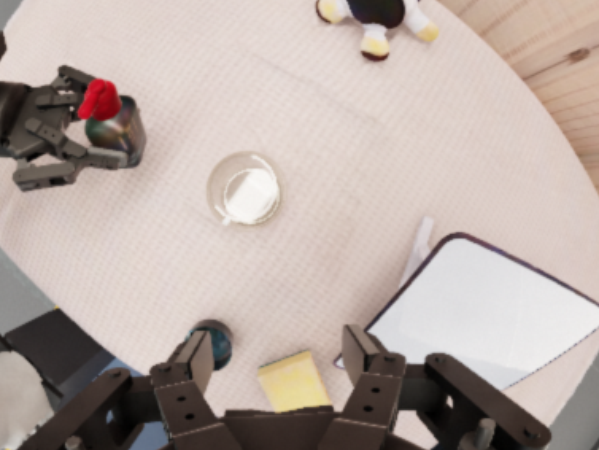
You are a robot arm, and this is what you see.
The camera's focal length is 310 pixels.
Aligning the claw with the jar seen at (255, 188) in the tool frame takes 22 mm left and 94 mm up.
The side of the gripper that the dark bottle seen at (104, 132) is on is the left.
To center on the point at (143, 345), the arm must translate left.
